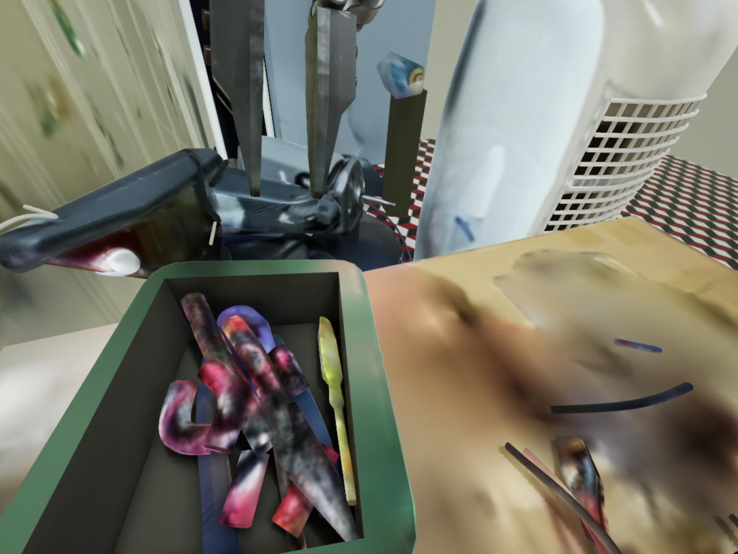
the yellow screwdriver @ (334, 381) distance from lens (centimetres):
18.8
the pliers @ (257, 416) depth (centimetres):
15.3
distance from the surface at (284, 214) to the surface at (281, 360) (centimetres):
25.6
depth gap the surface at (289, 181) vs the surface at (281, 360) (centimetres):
25.6
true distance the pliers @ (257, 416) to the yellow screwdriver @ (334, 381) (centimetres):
4.8
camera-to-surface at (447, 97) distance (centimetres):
54.5
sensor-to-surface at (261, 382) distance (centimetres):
16.3
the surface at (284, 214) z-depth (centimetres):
39.6
